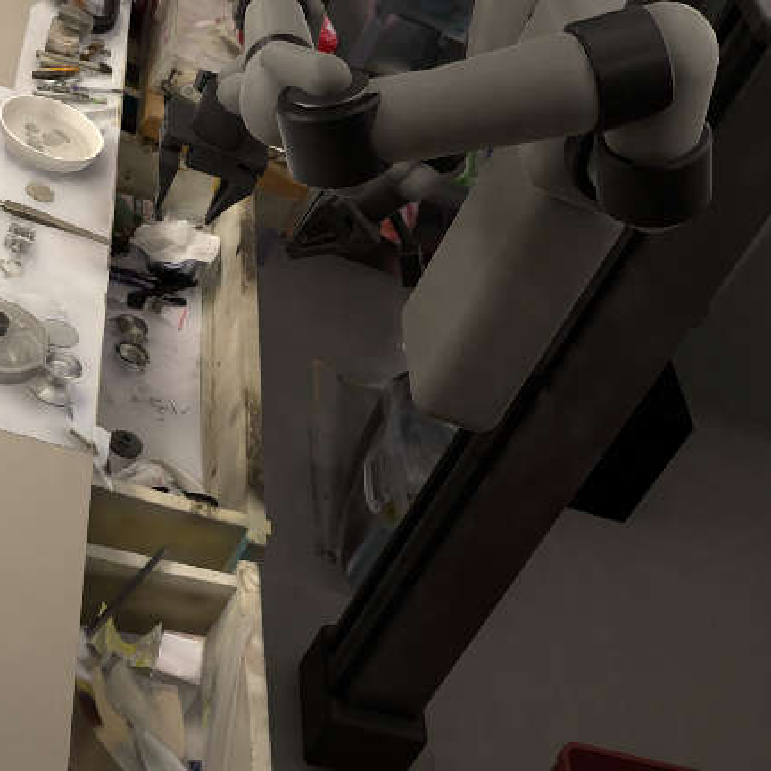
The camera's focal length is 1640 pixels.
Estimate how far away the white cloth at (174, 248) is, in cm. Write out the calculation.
Physical span ≈ 9.8 cm
Opposite edges: (130, 244), (217, 253)
Span in pixels = √((217 - 130)² + (253 - 244)²) = 87 px
Depth = focal length × physical span / span in pixels = 1640 × 9.8 / 87 = 184.7 cm
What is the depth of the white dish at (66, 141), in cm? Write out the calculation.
Physical span ≈ 10.7 cm
Opposite edges: (0, 109), (96, 157)
Span in pixels = √((96 - 0)² + (157 - 109)²) = 107 px
Depth = focal length × physical span / span in pixels = 1640 × 10.7 / 107 = 164.0 cm
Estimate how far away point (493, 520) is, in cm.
174.1
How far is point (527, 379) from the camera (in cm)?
164.7
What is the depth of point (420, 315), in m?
1.64
